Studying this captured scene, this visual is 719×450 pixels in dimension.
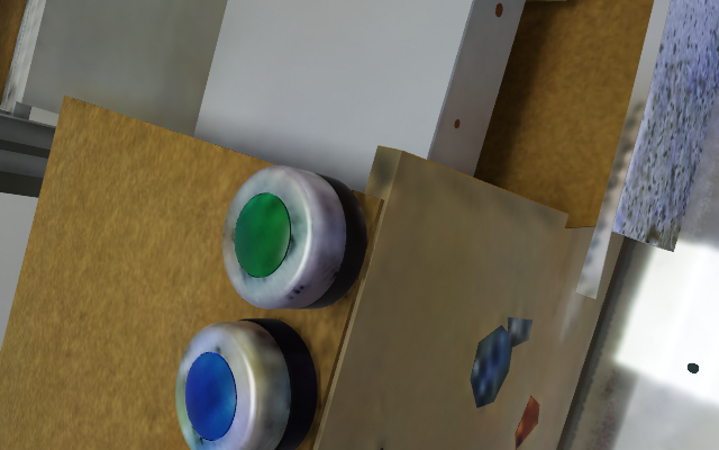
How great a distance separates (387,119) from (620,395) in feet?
1.292

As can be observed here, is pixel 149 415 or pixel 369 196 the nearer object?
pixel 369 196

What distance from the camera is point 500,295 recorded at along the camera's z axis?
1.243 ft

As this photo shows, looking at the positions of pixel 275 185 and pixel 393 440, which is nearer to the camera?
pixel 275 185

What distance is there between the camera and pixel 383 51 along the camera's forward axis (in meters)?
0.416

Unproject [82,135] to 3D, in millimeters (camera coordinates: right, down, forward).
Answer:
(-246, -79, 480)

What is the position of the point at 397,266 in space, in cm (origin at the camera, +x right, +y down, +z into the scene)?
(2.0, 2.1, 28.2)

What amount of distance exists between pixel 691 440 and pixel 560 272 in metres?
0.239

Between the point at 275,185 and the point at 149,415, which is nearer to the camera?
the point at 275,185

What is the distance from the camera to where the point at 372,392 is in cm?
29.5

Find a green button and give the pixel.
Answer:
(315, 279)

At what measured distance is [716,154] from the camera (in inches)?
21.04

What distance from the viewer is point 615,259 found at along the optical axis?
54.9 cm

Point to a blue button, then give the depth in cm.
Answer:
(267, 354), 25.7 cm

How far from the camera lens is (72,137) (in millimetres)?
493

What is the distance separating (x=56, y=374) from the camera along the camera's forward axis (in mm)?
458

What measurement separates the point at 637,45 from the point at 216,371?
38.2 centimetres

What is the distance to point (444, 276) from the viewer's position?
318 mm

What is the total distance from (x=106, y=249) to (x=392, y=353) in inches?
10.24
